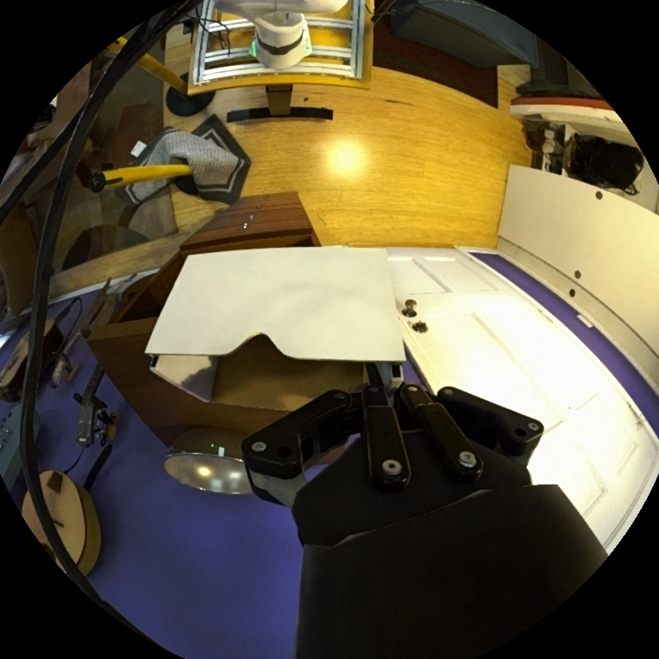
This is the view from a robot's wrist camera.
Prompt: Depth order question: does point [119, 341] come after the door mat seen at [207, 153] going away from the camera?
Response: no

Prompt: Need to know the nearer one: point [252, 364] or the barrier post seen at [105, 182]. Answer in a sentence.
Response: Pretty sure it's point [252, 364].

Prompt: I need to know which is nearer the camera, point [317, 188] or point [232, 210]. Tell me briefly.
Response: Point [232, 210], I think.

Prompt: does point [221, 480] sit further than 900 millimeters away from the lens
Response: no

